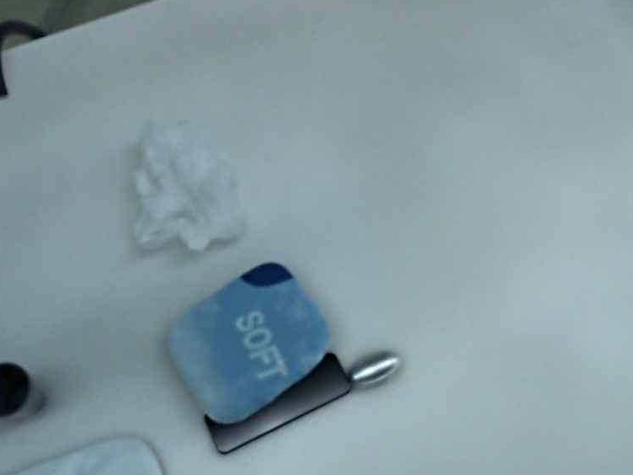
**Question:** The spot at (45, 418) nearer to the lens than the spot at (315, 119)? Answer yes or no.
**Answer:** yes

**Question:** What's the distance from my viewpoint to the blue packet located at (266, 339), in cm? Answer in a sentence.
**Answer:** The depth of the blue packet located at (266, 339) is 69.2 centimeters.

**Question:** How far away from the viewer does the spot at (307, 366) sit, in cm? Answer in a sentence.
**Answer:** Judging by eye, the spot at (307, 366) is 69.4 centimeters from the camera.

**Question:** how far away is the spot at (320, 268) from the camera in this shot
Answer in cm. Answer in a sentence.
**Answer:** Relative to the camera, the spot at (320, 268) sits at a depth of 77.0 centimeters.

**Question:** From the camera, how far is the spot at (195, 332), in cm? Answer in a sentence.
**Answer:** The spot at (195, 332) sits 69.5 centimeters from the camera.

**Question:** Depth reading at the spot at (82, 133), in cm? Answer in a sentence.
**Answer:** The distance between the camera and the spot at (82, 133) comes out to 81.6 centimeters.

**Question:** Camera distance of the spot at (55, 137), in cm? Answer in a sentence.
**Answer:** The estimated depth of the spot at (55, 137) from the camera is 81.3 centimeters.

